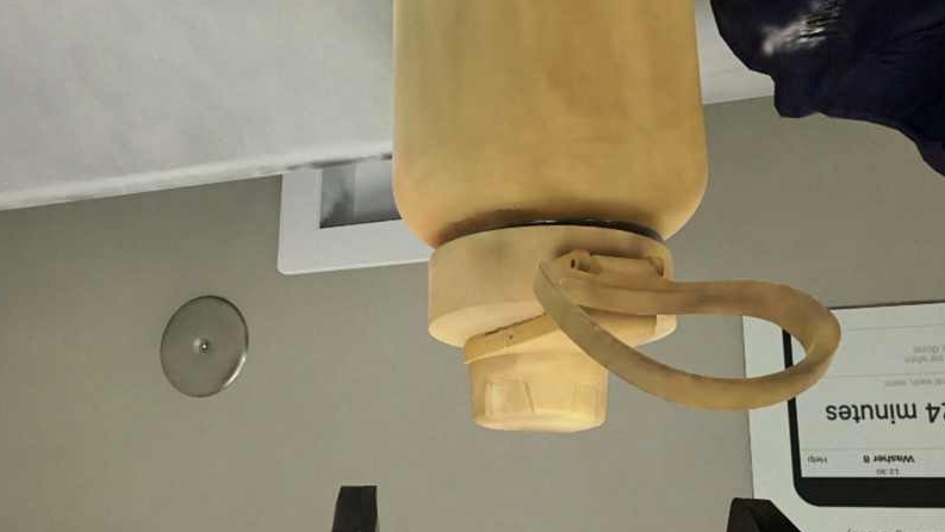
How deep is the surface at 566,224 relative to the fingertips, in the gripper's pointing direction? 6.7 cm in the pointing direction.
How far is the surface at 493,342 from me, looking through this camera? Approximately 23.9 cm.
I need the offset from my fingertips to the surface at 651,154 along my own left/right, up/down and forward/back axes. 3.6 cm to the right, 6.7 cm up and 6.8 cm forward, relative to the hand.
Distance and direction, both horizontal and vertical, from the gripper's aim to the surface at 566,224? Move 1.5 cm to the right and 5.0 cm up to align with the surface at 566,224.
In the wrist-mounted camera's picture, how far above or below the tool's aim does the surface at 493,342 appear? That's 1.7 cm up, gripper frame.
